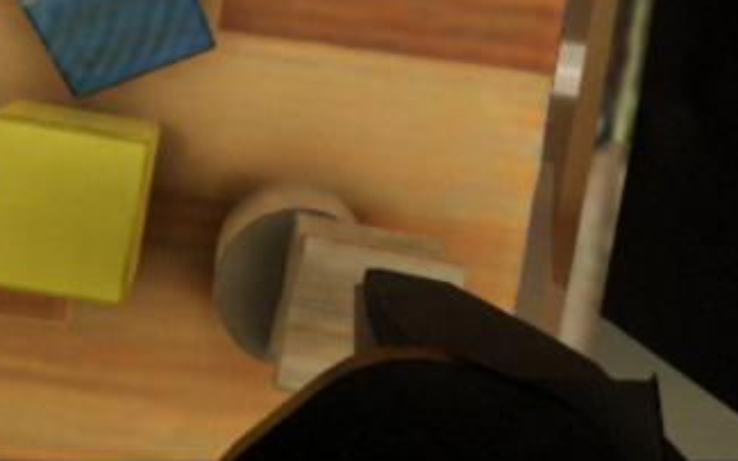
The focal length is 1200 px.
Depth to the yellow cube @ (85, 232), please. Tell me briefly.
Answer:
Around 20 cm.
Say whether the spot at (105, 266) is located less than 10 cm from the camera that shot this. Return a boolean.
Answer:
False
As seen in the photo, which lies farther from the camera: the spot at (73, 405) or the spot at (341, 380)? Tell me briefly.
Answer:
Farther: the spot at (73, 405)
Can you tell me which is farther away, the spot at (19, 30) or the spot at (305, 339)? Tell me briefly.
Answer:
The spot at (19, 30), it's more distant.
Depth reading at the spot at (398, 51)? Tell me briefly.
Answer:
About 23 cm.
From the camera, how far is the spot at (598, 439)? Tell me briefly.
Answer:
8 cm, roughly.
